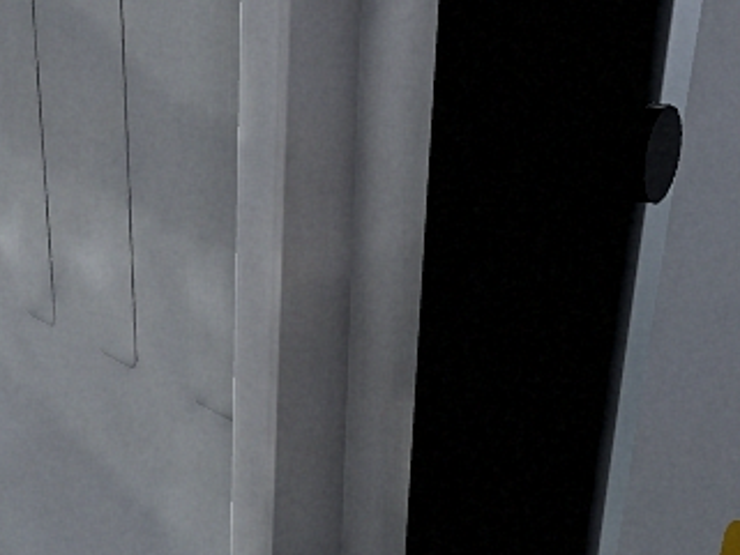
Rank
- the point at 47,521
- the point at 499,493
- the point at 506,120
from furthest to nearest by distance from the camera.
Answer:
the point at 47,521, the point at 499,493, the point at 506,120

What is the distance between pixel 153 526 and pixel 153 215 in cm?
9.5

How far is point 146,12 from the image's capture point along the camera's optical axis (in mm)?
175

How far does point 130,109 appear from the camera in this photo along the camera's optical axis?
18.7 centimetres

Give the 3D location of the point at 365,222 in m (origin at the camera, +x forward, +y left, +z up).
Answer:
(0.143, 0.001, 0.011)

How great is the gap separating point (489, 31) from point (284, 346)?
2.60 inches

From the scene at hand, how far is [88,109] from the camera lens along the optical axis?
19.9cm

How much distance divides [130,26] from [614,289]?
13.2 cm

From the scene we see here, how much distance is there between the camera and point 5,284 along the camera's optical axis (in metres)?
0.257

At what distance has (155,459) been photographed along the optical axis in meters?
0.212

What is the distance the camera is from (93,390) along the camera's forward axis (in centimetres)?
22.9

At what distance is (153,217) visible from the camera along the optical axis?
190 mm

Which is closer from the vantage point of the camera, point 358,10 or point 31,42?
point 358,10

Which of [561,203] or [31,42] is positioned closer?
[561,203]

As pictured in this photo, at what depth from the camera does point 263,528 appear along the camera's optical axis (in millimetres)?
148

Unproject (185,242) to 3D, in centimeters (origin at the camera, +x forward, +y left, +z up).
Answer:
(18.3, 4.6, 0.9)

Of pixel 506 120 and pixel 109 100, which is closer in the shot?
pixel 506 120

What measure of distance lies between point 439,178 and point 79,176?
13.0 centimetres

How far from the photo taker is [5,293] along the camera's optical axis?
0.259 meters

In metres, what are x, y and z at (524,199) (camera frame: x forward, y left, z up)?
(0.119, -0.025, 0.013)

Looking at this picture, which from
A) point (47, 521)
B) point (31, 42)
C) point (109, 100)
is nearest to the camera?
point (109, 100)

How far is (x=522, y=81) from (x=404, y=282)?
4.5 centimetres

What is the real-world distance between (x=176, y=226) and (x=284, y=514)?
77 millimetres
